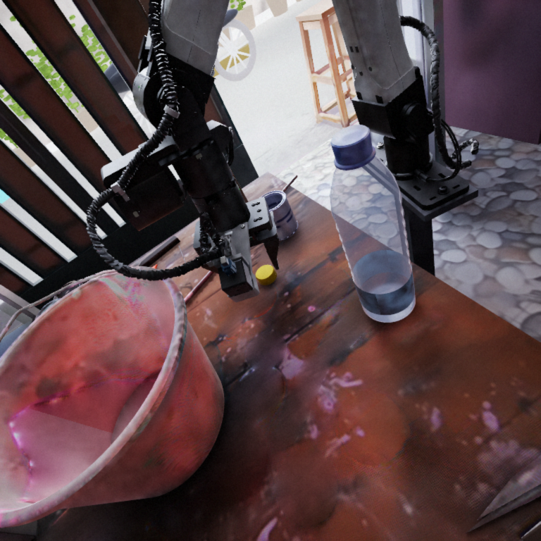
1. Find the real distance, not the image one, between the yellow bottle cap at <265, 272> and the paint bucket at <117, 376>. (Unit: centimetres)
25.1 centimetres.
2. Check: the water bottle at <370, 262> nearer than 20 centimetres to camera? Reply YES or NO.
NO.
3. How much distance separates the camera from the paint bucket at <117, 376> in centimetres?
44.5 centimetres.
